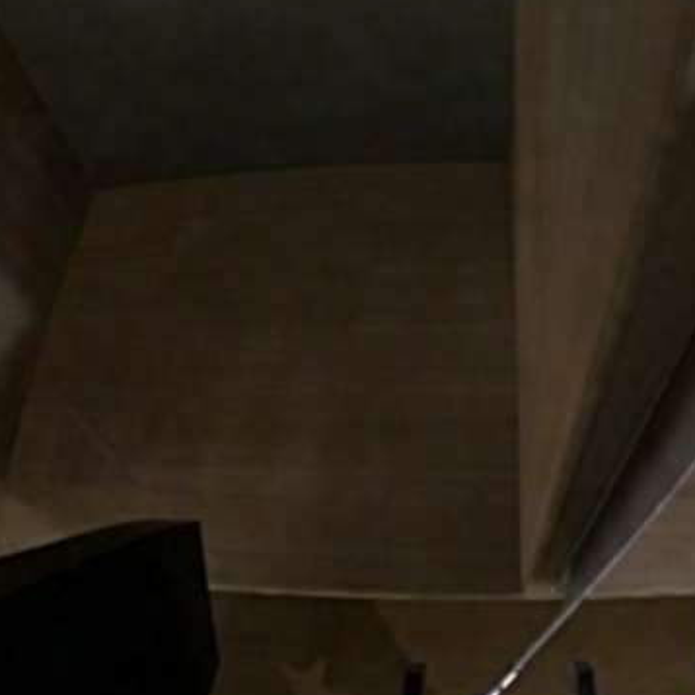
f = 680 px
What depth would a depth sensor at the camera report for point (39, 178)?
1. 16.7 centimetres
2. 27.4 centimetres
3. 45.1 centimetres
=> 3
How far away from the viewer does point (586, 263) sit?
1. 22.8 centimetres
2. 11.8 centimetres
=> 2
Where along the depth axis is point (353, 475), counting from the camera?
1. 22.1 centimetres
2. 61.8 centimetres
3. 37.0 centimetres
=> 3
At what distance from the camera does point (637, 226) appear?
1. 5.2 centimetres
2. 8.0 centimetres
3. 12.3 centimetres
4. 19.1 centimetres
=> 2
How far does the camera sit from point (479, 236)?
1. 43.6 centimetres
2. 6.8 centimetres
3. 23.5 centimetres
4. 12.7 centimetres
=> 1
